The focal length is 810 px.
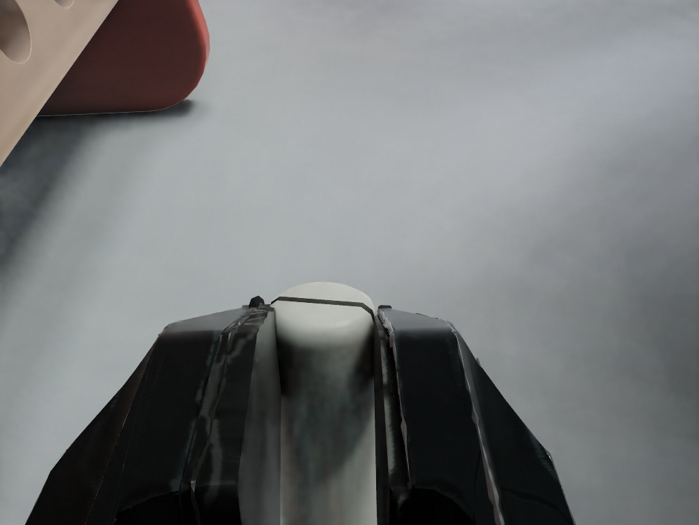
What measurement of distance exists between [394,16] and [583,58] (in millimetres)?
98

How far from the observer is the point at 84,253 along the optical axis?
0.264m

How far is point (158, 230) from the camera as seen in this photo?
0.272 metres

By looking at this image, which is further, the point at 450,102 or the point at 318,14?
the point at 318,14

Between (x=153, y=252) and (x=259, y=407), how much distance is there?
0.189 metres

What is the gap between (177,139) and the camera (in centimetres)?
31.8

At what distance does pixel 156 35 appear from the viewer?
1.034ft

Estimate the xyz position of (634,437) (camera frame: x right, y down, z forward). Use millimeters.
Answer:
(67, 41, 192)

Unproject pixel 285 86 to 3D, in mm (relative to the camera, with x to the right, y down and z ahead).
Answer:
(-27, -75, 347)

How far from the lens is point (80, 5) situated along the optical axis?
236 mm

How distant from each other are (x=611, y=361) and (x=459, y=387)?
0.489ft

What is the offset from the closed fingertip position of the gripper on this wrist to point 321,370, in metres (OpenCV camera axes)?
(0.000, 0.006, -0.010)

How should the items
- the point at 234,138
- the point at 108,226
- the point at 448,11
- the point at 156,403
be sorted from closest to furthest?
the point at 156,403 < the point at 108,226 < the point at 234,138 < the point at 448,11

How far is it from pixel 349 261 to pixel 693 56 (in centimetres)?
19.1

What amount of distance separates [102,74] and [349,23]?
127mm

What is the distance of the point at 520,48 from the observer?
0.360 meters

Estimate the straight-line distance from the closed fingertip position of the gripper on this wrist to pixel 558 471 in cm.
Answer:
9.6

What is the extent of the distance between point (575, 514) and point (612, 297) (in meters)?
0.074

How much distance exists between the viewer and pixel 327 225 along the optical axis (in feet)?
0.875

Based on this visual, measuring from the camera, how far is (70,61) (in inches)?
8.84

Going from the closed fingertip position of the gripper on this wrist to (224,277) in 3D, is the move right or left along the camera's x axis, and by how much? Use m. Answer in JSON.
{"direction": "left", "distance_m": 0.034}

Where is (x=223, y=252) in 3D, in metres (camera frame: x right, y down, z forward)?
(-0.040, -0.003, 0.259)

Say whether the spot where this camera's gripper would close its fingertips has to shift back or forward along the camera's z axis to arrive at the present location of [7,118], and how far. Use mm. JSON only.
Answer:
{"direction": "forward", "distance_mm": 75}

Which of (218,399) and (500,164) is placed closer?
(218,399)

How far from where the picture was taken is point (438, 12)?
0.397 meters

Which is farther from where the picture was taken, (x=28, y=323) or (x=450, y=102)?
(x=450, y=102)

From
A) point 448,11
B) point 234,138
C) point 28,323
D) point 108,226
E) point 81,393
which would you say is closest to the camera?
point 81,393
